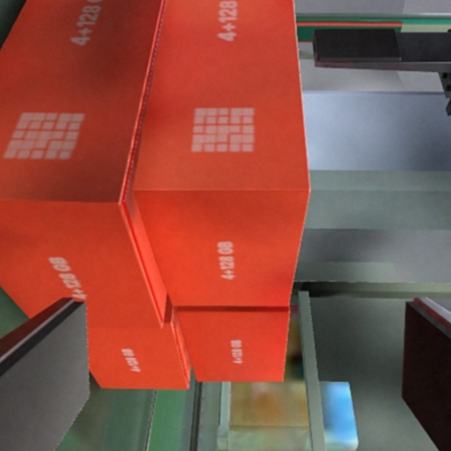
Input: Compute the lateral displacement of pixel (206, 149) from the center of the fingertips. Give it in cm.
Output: Best guess: 1.2 cm left.
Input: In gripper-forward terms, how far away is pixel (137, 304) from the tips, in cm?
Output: Looks like 4.6 cm.
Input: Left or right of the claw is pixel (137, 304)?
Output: Left, judging by the image.
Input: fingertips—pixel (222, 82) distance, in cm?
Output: 9.1 cm, roughly.
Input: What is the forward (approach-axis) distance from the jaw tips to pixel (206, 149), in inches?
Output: 0.9 in along the approach axis.
